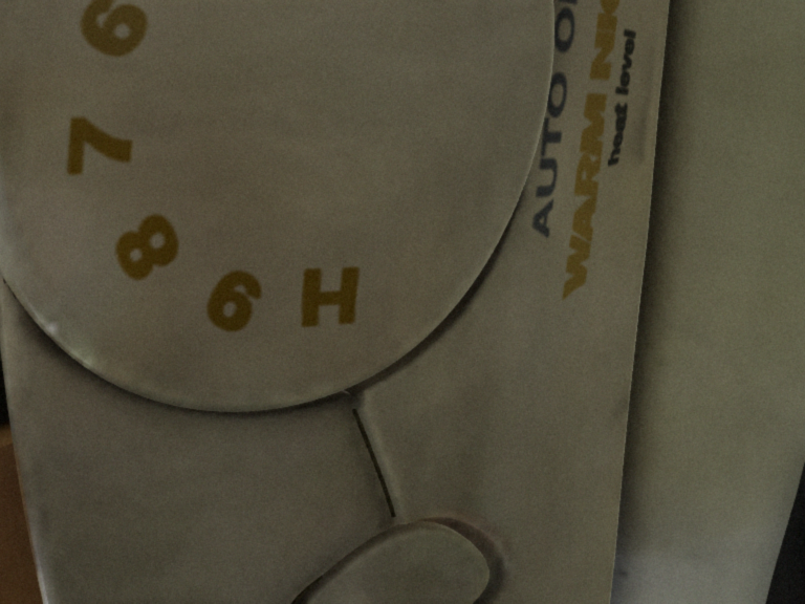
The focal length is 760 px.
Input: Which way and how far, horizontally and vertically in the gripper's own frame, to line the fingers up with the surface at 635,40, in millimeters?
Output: right by 33 millimetres, up by 45 millimetres
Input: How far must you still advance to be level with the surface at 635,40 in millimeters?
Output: 19 millimetres
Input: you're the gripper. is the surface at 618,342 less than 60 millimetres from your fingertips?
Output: yes
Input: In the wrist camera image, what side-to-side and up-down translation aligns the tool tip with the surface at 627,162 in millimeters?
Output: right by 33 millimetres, up by 31 millimetres
